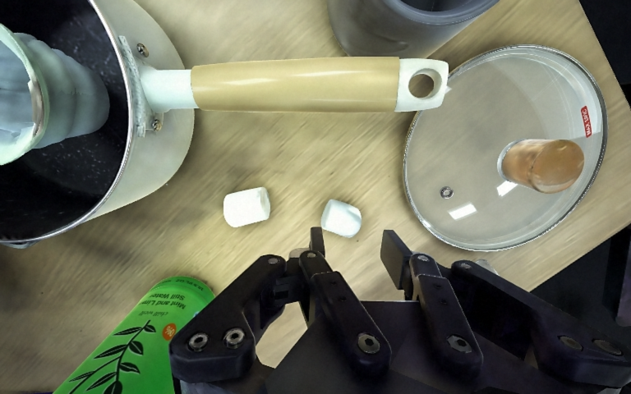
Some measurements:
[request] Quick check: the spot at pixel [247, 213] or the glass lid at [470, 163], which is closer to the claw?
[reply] spot at pixel [247, 213]
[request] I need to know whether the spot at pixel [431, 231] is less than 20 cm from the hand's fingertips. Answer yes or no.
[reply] Yes.
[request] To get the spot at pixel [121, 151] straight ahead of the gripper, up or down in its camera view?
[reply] up
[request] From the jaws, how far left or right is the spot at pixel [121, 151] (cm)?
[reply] 18.1 to the left
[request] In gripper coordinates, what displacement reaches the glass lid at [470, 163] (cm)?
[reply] 9.7 to the right; 4.8 up; 3.4 forward
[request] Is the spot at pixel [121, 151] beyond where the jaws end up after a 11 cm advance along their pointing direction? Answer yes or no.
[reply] No.
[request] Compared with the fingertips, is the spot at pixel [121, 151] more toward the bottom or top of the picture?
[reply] Top.
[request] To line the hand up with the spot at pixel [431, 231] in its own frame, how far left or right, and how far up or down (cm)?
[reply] 8.0 to the right; 1.4 down
